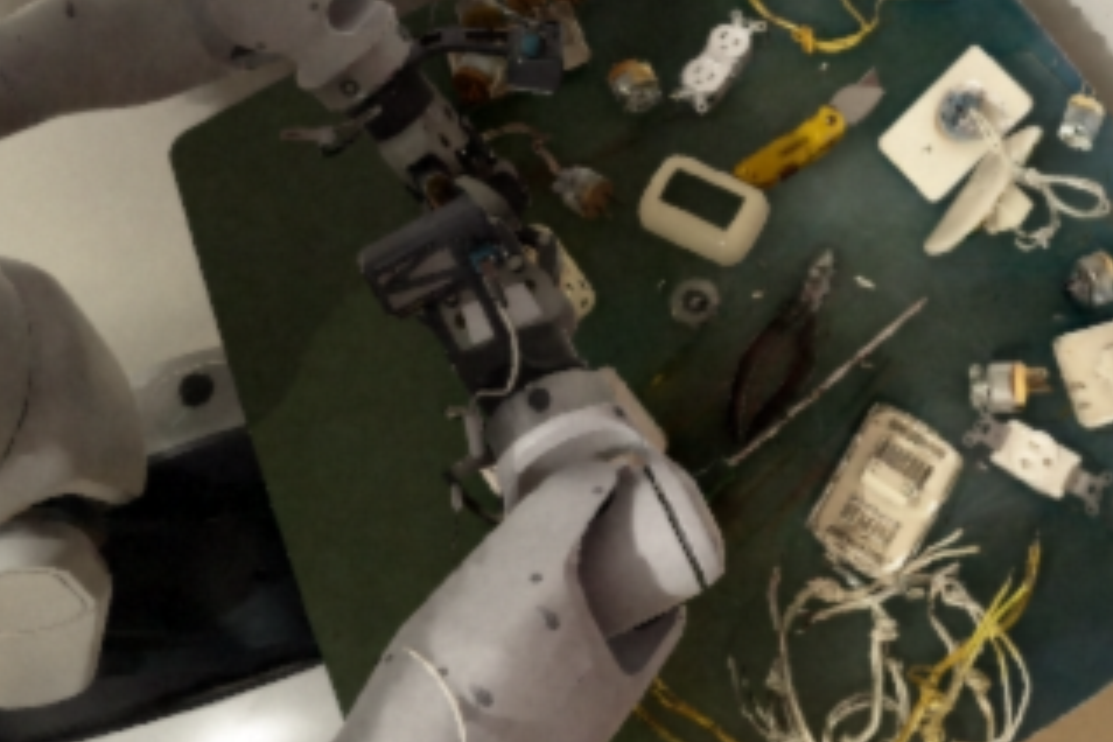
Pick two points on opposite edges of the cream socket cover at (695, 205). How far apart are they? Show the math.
True size ≈ 9.0 cm
Opposite edges: (651, 183), (755, 235)
Size in the image = √((755 - 651)² + (235 - 183)²) = 116 px
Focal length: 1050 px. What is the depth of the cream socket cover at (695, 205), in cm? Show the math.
Depth = focal length × true size / size in the image = 1050 × 9.0 / 116 = 81.5 cm
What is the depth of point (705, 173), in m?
0.776
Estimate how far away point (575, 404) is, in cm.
54.0
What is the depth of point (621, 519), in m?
0.504
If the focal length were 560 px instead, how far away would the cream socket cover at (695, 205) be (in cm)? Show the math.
Depth = focal length × true size / size in the image = 560 × 9.0 / 116 = 43.4 cm
